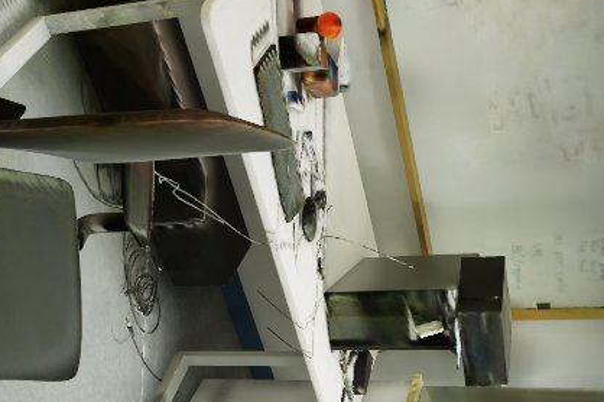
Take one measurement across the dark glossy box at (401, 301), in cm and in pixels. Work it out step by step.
Actual size ≈ 41.9 cm
Endpoints: (326, 290), (456, 309)
Apparent size = sqrt((456 - 326)^2 + (309 - 290)^2) = 131 px
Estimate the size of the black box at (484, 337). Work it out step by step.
Actual size ≈ 40.6 cm
Endpoints: (484, 255), (484, 385)
Apparent size = 385 - 255 = 130 px
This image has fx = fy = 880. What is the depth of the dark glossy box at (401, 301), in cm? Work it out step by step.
Distance = focal length * actual size / apparent size = 880 * 41.9 / 131 = 281.5 cm
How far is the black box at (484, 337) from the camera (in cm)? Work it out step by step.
Distance = focal length * actual size / apparent size = 880 * 40.6 / 130 = 274.8 cm
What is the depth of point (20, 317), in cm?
181.1
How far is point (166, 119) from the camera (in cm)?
149.9
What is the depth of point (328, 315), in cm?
278.8
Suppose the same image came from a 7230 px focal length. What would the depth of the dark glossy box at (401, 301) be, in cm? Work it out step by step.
Distance = focal length * actual size / apparent size = 7230 * 41.9 / 131 = 2312.5 cm
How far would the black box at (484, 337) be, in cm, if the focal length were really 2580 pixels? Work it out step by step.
Distance = focal length * actual size / apparent size = 2580 * 40.6 / 130 = 805.8 cm
